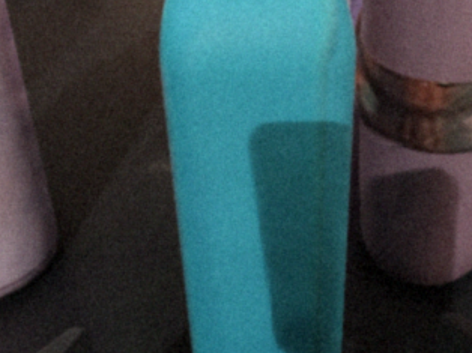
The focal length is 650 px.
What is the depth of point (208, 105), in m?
0.108
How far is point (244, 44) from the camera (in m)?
0.105
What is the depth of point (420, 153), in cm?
17.7
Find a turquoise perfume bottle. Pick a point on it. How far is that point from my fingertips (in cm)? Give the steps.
Where the fingertips would meet: at (266, 348), depth ≈ 11.6 cm
Turquoise perfume bottle: at (265, 329), depth ≈ 13.5 cm
Forward = object depth - fingertip depth = 13.5 - 11.6 = 1.9 cm
Right of the fingertips ≈ 0.0 cm
Down from the fingertips ≈ 0.2 cm
Total distance = sqrt(forward^2 + right^2 + down^2) = sqrt(1.9^2 + 0.0^2 + 0.2^2) = 1.9 cm
